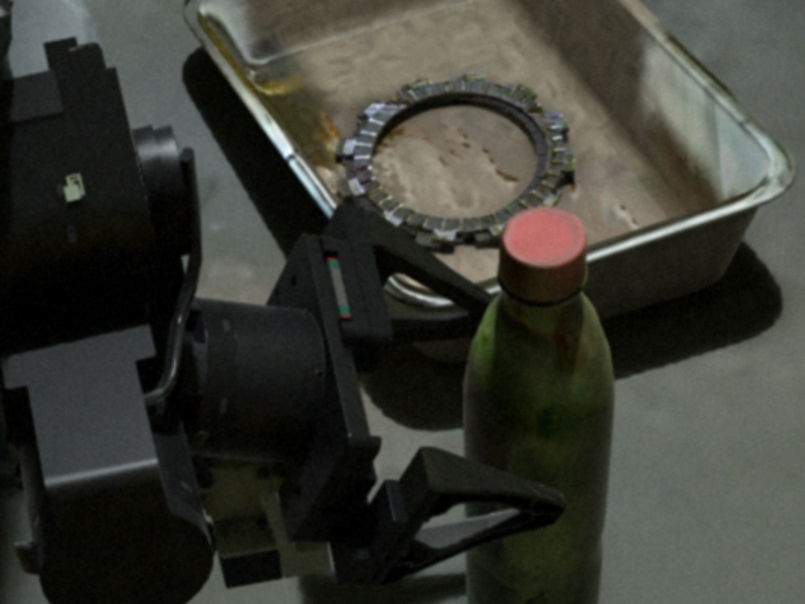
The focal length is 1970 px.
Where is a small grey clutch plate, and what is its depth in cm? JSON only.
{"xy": [560, 164], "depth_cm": 101.9}
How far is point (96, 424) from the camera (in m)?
0.620
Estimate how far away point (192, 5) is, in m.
1.057
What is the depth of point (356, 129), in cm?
104.8
